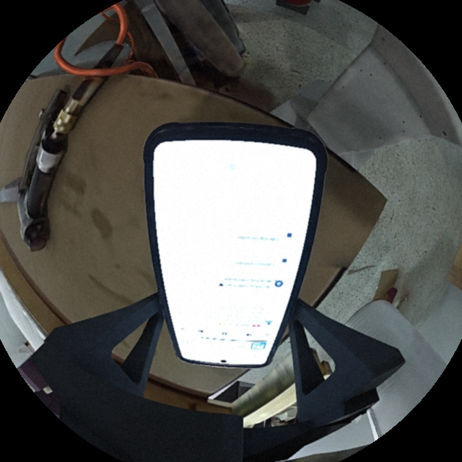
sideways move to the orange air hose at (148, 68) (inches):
left: 4.5
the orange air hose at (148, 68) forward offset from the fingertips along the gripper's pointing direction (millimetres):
124
